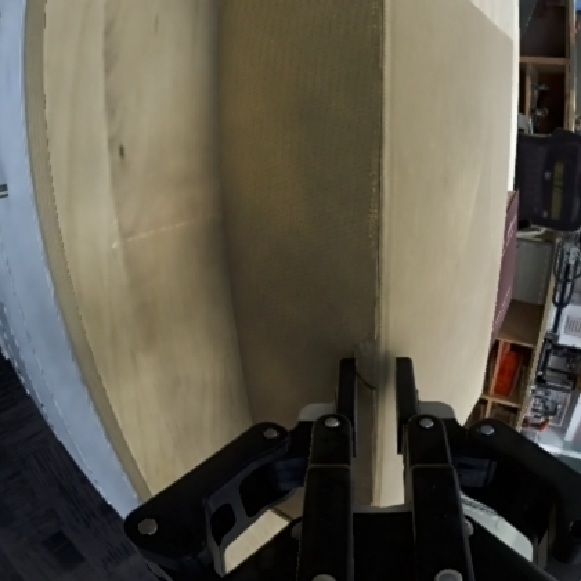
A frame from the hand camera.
Identify the one closer to the camera: the surface at (212,338) or the surface at (410,98).
Answer:
Should be the surface at (410,98).
What's the camera's distance to the surface at (497,260)?
Answer:
293 millimetres, roughly.
Assess if the surface at (3,143) is at a larger distance from the camera than the surface at (28,67). True or false?
Answer:
true
Estimate the real-world distance between the surface at (3,143) and the surface at (410,98).
Answer:
Roughly 216 millimetres in a straight line.
I'm wondering how far the surface at (212,338) is from the surface at (28,67).
Answer:
They're about 147 millimetres apart.
What distance separates the surface at (421,277) from the camera?
Answer:
It's 171 millimetres away.
